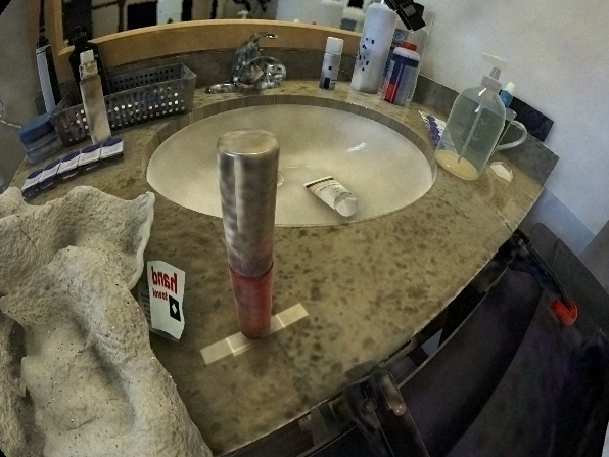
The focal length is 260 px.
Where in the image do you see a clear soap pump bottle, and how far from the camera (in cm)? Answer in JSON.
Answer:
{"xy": [473, 124], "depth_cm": 26.5}

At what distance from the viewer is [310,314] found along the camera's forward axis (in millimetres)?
154

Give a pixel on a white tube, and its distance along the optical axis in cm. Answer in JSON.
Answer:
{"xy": [330, 191], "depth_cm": 43.0}

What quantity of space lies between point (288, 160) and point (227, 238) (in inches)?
19.10

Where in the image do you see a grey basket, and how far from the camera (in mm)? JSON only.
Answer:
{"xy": [180, 71], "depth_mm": 401}

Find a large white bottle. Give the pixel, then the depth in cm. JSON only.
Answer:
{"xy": [377, 24], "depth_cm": 43.8}

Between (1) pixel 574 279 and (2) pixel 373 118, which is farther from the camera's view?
(2) pixel 373 118

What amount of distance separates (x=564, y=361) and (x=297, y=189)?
0.481 m

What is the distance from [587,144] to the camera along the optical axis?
0.931ft

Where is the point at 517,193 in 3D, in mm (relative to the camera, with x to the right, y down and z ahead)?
(353, -59, 333)

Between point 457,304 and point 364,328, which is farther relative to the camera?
point 457,304

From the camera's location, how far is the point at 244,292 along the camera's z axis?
0.101 metres

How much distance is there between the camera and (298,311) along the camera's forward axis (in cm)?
15.5

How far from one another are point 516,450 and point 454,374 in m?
0.075

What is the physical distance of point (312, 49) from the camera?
53.6 cm

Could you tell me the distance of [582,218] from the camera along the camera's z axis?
1.084 feet

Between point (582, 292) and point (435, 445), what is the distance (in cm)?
27.7

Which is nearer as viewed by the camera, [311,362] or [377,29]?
[311,362]

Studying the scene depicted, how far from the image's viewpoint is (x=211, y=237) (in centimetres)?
18.7

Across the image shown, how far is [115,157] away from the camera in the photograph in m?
0.240

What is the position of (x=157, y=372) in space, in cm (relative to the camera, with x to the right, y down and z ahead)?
(-5.6, 5.4, 7.8)
